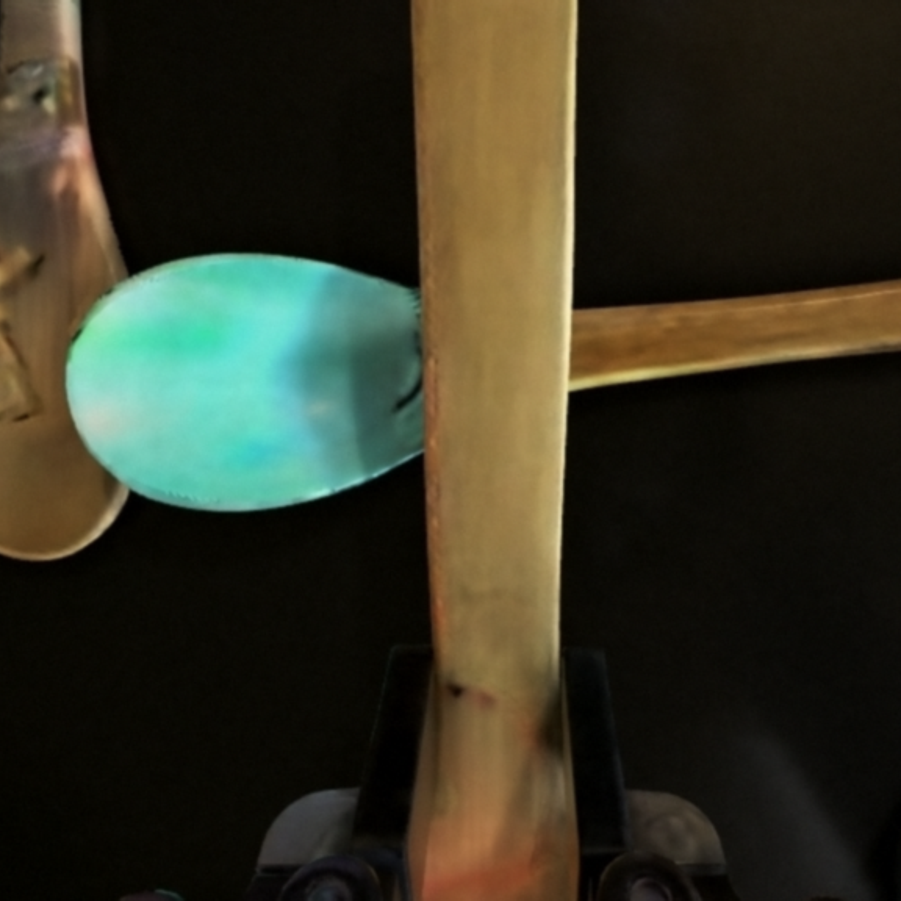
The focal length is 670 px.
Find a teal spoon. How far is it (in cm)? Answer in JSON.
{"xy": [149, 368], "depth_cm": 14.7}
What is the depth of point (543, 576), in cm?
10.9
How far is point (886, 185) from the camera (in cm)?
15.9
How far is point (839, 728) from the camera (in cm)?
17.8
